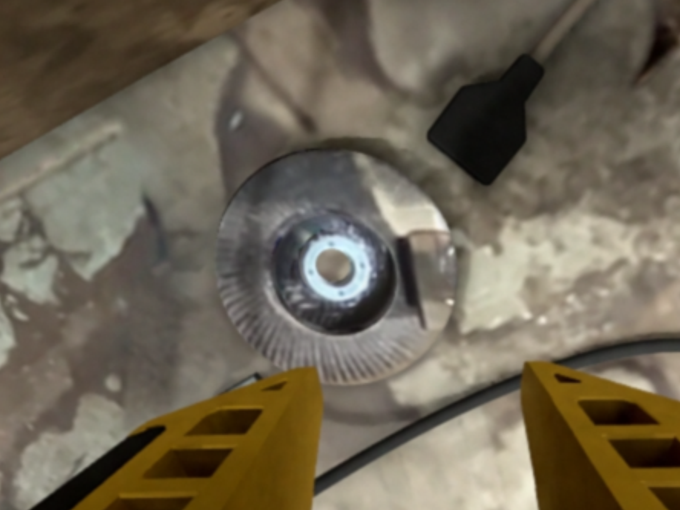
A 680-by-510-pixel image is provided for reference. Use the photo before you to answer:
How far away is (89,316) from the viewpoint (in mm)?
217

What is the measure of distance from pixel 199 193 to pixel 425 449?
0.551 ft

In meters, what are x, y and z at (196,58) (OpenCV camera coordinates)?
(-0.056, -0.082, 0.180)

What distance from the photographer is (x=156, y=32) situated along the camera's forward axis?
0.16 meters

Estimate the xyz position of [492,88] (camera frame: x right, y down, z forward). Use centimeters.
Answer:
(6.1, -6.4, 14.3)

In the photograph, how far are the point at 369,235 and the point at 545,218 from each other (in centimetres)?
8.0

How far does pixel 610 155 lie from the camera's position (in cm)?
14.9

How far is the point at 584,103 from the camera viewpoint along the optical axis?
0.485 feet

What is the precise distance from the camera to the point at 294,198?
16.6cm

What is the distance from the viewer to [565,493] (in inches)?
2.28

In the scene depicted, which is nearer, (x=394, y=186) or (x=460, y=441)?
(x=394, y=186)

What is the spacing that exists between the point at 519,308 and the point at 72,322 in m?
0.22

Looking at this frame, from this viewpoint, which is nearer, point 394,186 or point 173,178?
point 394,186

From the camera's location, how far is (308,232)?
18.2cm

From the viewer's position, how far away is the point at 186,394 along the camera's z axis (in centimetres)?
21.4

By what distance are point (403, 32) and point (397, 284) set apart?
10.4cm

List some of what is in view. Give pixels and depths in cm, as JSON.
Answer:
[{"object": "power cord", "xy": [651, 345], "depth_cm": 15.2}, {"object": "power cable", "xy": [477, 147], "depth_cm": 14.8}, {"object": "flap disc", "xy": [375, 331], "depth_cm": 17.0}]
